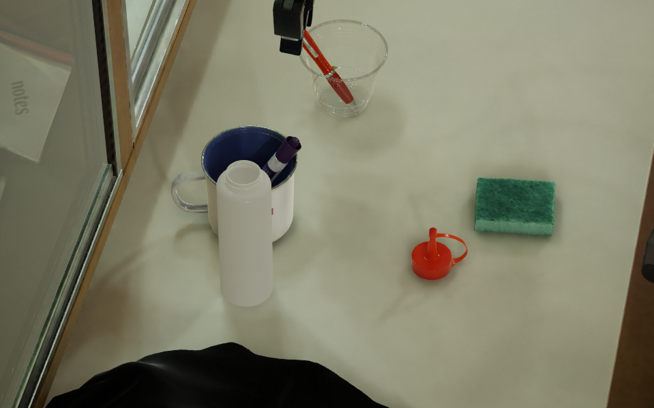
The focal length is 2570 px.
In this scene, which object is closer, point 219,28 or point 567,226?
point 567,226

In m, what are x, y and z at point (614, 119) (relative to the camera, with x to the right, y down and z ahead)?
(0.308, -0.091, 2.753)

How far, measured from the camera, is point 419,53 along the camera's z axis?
2824mm

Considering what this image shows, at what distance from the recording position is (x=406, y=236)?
2633 mm

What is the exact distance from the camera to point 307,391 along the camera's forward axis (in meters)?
2.406

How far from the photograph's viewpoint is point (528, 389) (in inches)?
98.11

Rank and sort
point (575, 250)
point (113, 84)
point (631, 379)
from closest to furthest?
point (113, 84), point (575, 250), point (631, 379)

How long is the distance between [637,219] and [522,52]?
274 mm

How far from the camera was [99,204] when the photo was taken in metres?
2.500

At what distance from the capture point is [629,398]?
11.401ft

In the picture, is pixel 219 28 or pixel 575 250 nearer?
pixel 575 250

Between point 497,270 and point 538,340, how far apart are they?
100 millimetres

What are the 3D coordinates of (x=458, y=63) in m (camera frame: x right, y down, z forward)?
(0.144, -0.154, 2.813)

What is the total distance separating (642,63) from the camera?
9.231 ft

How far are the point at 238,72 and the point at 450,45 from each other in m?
0.237

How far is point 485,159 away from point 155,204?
0.352m

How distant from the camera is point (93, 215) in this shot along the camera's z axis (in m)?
2.483
